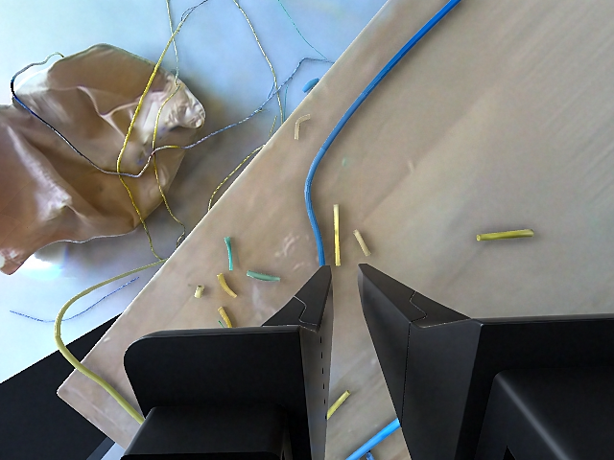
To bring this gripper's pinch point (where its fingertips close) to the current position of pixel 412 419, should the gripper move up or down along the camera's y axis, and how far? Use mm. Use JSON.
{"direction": "down", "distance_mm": 28}

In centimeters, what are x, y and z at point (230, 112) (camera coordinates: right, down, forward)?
(-18.3, -28.4, 60.2)

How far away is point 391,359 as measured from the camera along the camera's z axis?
0.07 m

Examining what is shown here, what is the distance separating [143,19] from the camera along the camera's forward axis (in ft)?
1.93

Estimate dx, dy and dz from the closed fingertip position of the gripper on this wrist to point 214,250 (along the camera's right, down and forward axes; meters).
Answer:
(-0.074, -0.008, 0.043)

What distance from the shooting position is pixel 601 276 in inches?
5.45

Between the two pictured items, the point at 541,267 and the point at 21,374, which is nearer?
the point at 541,267

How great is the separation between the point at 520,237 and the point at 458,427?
0.13m

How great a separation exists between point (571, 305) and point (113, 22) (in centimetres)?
92.7

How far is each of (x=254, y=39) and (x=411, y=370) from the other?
2.341ft

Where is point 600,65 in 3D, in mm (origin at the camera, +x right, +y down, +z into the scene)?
(151, -85, 124)

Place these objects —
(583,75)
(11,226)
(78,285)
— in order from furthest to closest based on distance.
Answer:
(78,285) → (11,226) → (583,75)

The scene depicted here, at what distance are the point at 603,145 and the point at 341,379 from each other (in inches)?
7.87

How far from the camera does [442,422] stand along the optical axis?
4.8cm

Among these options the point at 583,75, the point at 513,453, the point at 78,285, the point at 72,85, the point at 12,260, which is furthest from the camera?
the point at 78,285

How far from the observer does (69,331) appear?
726 millimetres

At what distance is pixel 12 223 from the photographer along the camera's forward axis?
0.55m

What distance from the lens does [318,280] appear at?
0.09m

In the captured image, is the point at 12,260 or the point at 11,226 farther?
the point at 12,260

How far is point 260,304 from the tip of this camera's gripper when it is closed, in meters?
0.07

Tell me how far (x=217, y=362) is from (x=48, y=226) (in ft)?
2.47

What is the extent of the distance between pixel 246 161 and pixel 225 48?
10.20 inches

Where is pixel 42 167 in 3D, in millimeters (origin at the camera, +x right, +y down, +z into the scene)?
(-520, -124, 502)

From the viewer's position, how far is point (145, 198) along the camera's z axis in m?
0.59

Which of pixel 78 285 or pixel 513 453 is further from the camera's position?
pixel 78 285

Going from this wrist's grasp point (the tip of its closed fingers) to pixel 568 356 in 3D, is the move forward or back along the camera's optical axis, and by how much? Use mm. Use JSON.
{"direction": "back", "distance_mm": 75}

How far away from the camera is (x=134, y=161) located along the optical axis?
543mm
